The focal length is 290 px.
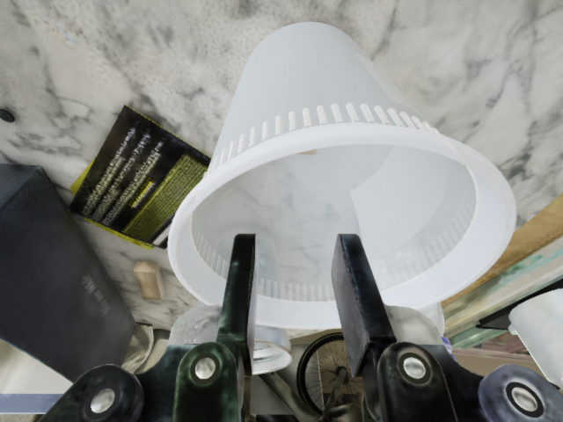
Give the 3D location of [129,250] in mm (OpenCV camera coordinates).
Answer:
(-176, 45, 330)

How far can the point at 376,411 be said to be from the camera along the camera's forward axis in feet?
0.222

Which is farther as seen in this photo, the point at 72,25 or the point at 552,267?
the point at 552,267

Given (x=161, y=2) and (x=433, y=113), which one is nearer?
(x=161, y=2)

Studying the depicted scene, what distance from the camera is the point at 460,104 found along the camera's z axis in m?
0.208

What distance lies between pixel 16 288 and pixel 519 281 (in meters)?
0.559

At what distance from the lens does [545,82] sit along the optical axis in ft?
0.650

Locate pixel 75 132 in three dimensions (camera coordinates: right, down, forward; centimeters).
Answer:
(-15.6, -5.9, 21.5)

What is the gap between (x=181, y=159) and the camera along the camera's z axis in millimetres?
233

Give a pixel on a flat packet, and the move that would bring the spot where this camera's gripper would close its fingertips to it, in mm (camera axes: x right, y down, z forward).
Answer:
[140, 244], offset (-163, 24, 218)

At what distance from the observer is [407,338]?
0.070 metres

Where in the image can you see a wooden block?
(145, 281)

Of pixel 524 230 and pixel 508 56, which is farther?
pixel 524 230

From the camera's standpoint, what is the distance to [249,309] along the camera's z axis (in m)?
0.072

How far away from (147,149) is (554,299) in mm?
508

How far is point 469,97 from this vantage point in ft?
0.670

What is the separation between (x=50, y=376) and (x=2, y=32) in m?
0.425

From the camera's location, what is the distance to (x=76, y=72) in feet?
0.602

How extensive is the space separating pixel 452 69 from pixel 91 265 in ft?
1.219
